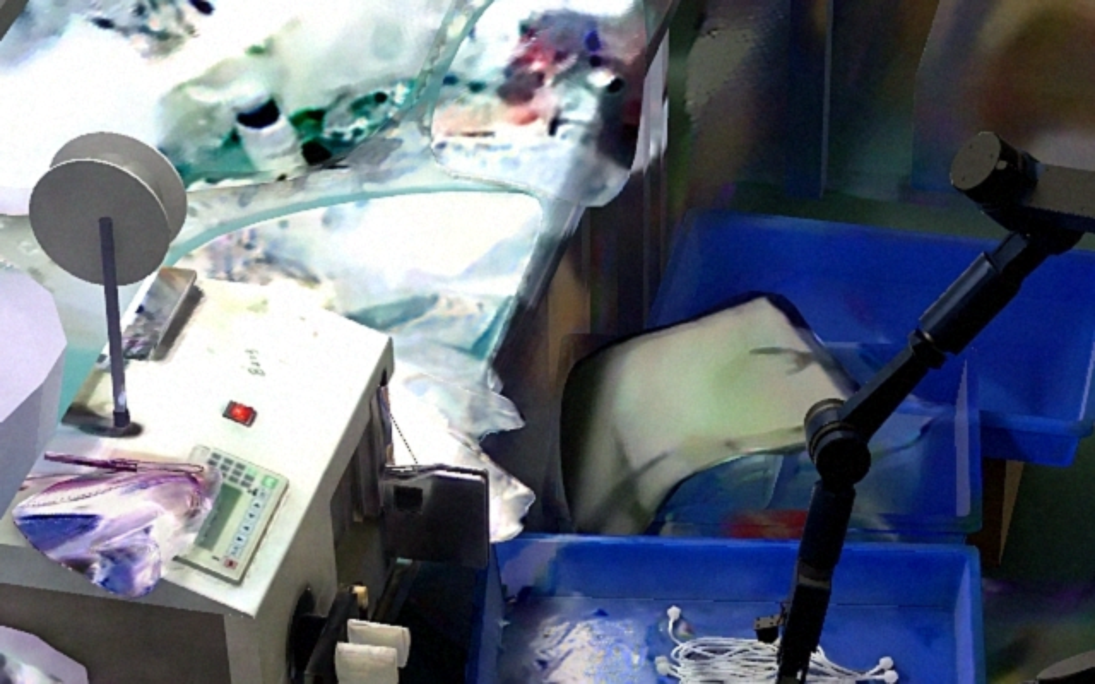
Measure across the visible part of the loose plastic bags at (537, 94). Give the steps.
Physical size ≈ 28.0 cm
Edge pixels: (441, 84), (641, 106)
Apparent size = sqrt((641 - 441)^2 + (106 - 84)^2) = 201 px
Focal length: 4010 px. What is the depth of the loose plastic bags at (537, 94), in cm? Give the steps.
Depth = focal length * physical size / apparent size = 4010 * 28.0 / 201 = 558.6 cm
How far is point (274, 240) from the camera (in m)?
5.117
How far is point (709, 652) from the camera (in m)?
4.877
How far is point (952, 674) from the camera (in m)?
4.839
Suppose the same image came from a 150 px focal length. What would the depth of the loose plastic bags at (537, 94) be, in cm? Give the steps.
Depth = focal length * physical size / apparent size = 150 * 28.0 / 201 = 20.9 cm
